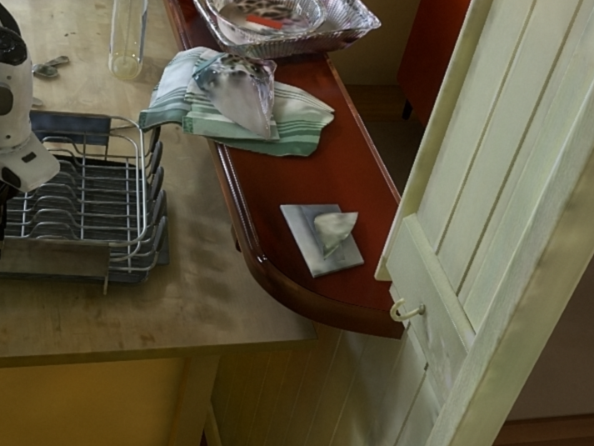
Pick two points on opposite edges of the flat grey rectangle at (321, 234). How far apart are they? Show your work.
Actual size ≈ 8.9 cm
Endpoints: (296, 241), (354, 225)
Size in the image = √((354 − 296)² + (241 − 225)²) = 60 px
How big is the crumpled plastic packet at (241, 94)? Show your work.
Actual size ≈ 12.7 cm
Endpoints: (199, 88), (274, 100)
Size in the image = √((274 − 199)² + (100 − 88)²) = 76 px
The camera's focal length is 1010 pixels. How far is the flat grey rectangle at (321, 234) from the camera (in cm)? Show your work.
Distance from the camera = focal length × actual size / size in the image = 1010 × 8.9 / 60 = 149.8 cm
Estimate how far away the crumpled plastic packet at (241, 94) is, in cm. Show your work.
Distance from the camera = focal length × actual size / size in the image = 1010 × 12.7 / 76 = 168.8 cm
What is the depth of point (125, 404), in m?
1.749
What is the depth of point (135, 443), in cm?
183.2
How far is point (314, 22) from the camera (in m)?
1.884
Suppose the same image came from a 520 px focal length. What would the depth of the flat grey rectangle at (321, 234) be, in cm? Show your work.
Distance from the camera = focal length × actual size / size in the image = 520 × 8.9 / 60 = 77.1 cm
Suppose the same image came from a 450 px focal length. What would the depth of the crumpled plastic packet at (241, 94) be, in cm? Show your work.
Distance from the camera = focal length × actual size / size in the image = 450 × 12.7 / 76 = 75.2 cm
